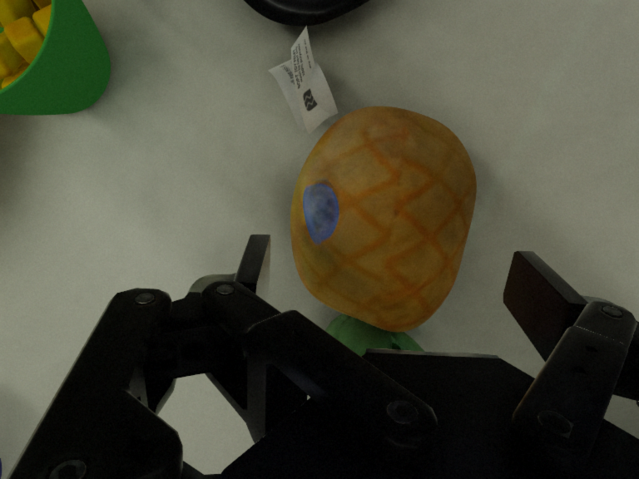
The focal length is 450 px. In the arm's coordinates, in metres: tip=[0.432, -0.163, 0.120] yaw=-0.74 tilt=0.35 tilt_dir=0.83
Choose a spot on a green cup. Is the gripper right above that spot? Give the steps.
Green cup: at (50, 83)
Where the gripper would land: (360, 240)
Error right in the image ≈ -0.135 m
Error up in the image ≈ 0.059 m
Image right, in the arm's axes = (cos(yaw), sin(yaw)) = (cos(-0.74), sin(-0.74)) = (0.738, -0.674)
Image up, in the arm's axes = (-sin(yaw), cos(yaw)) = (0.674, 0.738)
Move = error right × image right + error up × image up = -0.135 × (0.738, -0.674) + 0.059 × (0.674, 0.738) = (-0.060, 0.135) m
New position = tip + move = (0.432, -0.163) + (-0.060, 0.135) = (0.372, -0.028) m
Length of the move = √((-0.060)² + 0.135²) = 0.148 m
Lined up (within 0.02 m)? 0.148 ≥ 0.02, so no
